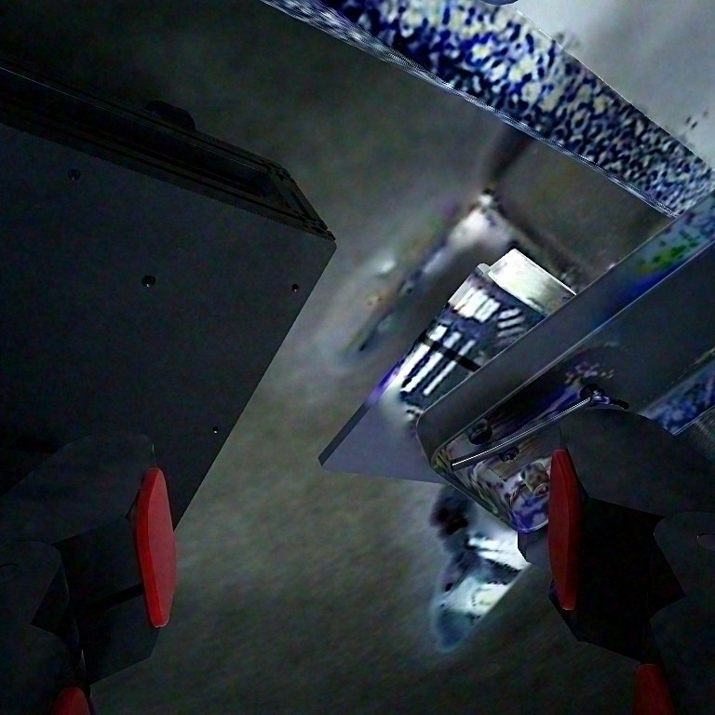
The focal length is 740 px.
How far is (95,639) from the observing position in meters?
0.164

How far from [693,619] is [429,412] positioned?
0.379 feet

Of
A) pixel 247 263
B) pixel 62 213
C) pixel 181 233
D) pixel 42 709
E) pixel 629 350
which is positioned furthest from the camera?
pixel 247 263

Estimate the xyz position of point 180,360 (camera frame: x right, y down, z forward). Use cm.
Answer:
(-18.1, 0.3, 75.8)

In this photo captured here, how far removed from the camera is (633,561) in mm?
158

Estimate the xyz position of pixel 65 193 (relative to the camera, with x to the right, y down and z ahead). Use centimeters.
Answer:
(-23.9, -13.5, 60.9)

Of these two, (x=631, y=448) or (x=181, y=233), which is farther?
(x=181, y=233)

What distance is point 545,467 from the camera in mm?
268

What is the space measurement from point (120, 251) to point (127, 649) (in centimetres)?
53.9

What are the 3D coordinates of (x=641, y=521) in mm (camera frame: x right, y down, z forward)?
(59, 34, 154)

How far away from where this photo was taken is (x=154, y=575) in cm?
17.0

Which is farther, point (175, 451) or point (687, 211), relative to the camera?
point (175, 451)

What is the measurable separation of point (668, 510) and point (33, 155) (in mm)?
566

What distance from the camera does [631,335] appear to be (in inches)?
9.21

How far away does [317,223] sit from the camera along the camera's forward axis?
2.489ft

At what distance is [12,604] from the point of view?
13.2 cm

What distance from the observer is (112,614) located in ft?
0.542

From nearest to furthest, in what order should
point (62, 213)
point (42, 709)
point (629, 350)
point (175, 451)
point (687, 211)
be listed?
point (42, 709) < point (687, 211) < point (629, 350) < point (62, 213) < point (175, 451)

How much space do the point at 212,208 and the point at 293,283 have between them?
123mm

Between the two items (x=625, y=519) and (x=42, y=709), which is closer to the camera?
(x=42, y=709)

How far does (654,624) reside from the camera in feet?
0.396

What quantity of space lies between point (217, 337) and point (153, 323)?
0.069 meters
